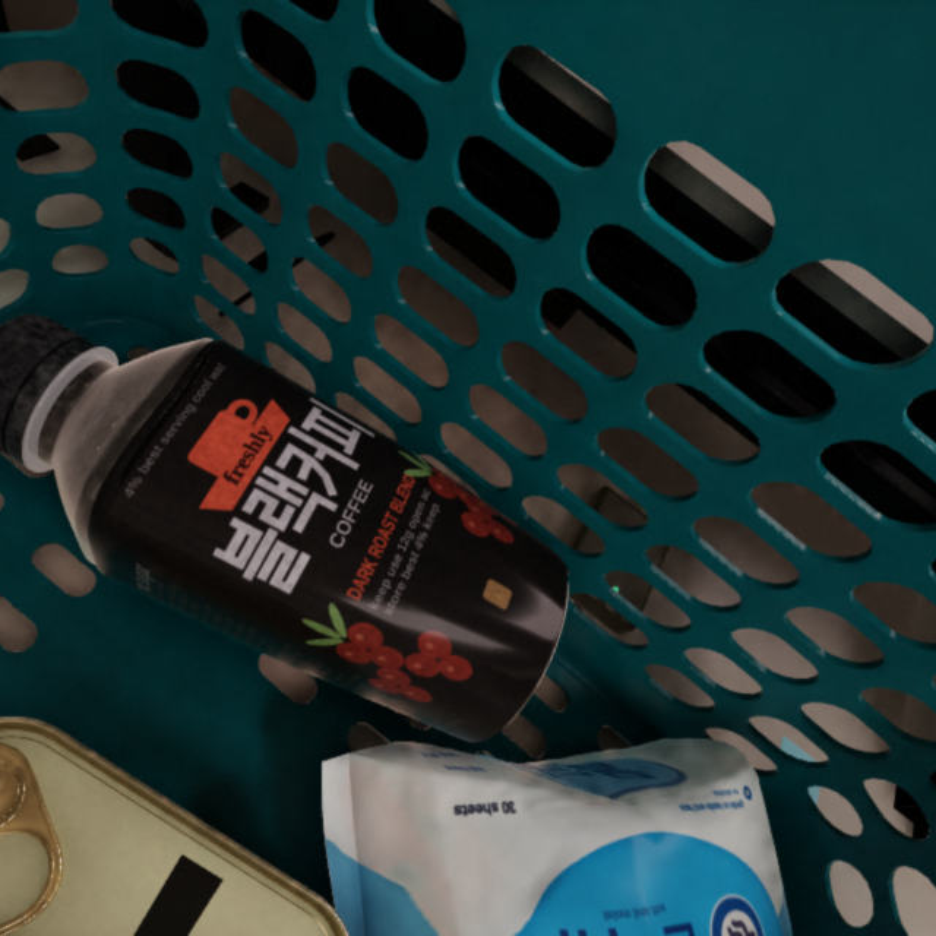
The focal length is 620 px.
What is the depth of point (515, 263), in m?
0.143
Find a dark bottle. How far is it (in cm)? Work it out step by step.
Position in the image: (218, 436)
Edges: (47, 388), (540, 679)
Apparent size = sqrt((540 - 47)**2 + (679 - 388)**2) = 572 px
Real size ~ 14.6 cm
Distance from the camera = focal length * real size / apparent size = 620 * 14.6 / 572 = 15.8 cm
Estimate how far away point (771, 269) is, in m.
0.115
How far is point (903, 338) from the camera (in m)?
0.122
